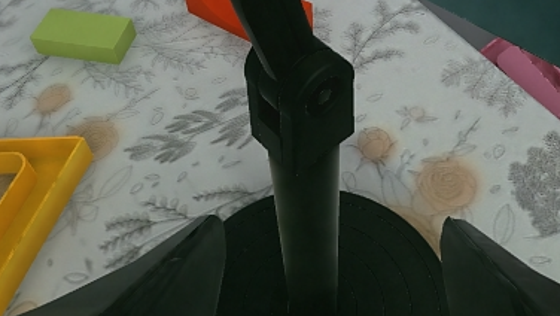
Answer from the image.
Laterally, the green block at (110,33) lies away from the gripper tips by 122mm to the left.
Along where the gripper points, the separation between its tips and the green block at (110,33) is 173mm.
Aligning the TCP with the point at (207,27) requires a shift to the left.
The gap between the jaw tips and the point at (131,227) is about 153mm.
